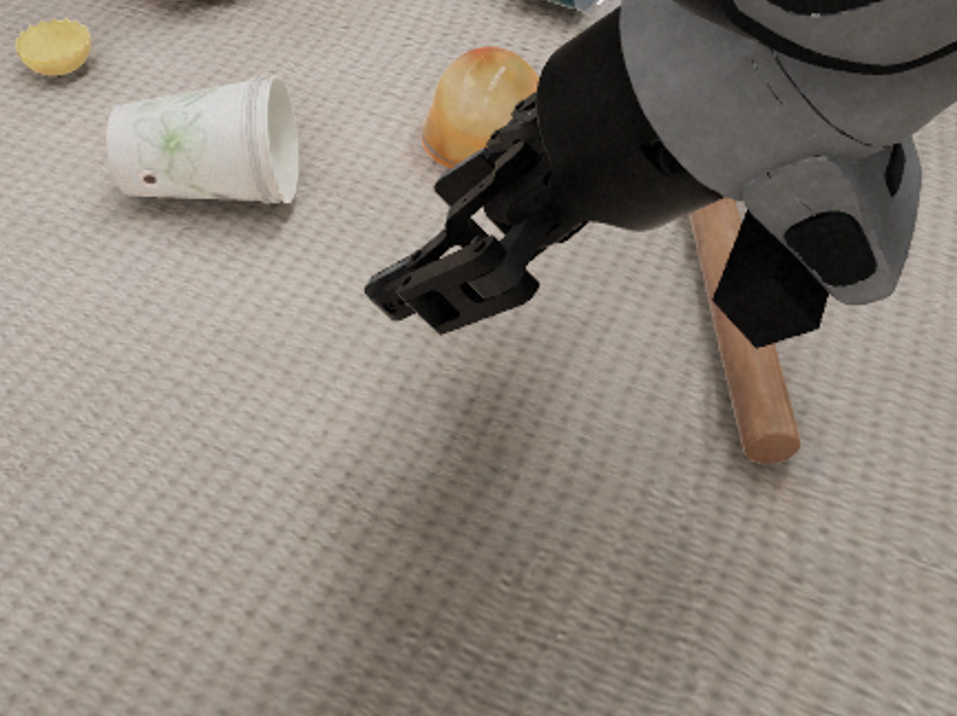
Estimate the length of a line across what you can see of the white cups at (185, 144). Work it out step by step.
Real size ~ 5.8 cm
Endpoints: (180, 92), (191, 198)
Size in the image = sqrt((191 - 180)**2 + (198 - 92)**2) = 107 px
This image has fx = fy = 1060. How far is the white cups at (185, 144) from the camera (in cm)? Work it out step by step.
Depth = focal length * real size / size in the image = 1060 * 5.8 / 107 = 57.5 cm
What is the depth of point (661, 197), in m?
0.35
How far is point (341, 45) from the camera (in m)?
0.73
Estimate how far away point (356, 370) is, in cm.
53.3
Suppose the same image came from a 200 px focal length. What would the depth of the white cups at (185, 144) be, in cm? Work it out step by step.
Depth = focal length * real size / size in the image = 200 * 5.8 / 107 = 10.8 cm
